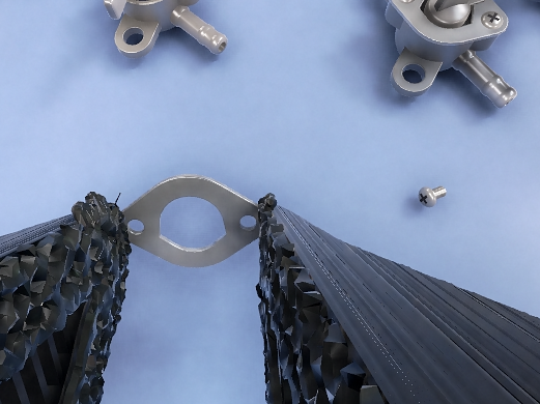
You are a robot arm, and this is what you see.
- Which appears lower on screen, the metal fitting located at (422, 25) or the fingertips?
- The fingertips
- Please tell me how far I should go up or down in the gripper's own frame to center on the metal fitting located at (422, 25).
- Up by 0.032m
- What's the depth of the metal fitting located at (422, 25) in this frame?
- 0.123m
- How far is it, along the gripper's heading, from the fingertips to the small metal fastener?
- 0.025m
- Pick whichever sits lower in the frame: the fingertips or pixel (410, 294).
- Pixel (410, 294)
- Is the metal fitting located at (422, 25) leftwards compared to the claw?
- Nope
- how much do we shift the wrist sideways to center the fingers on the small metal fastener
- Right by 0.057m
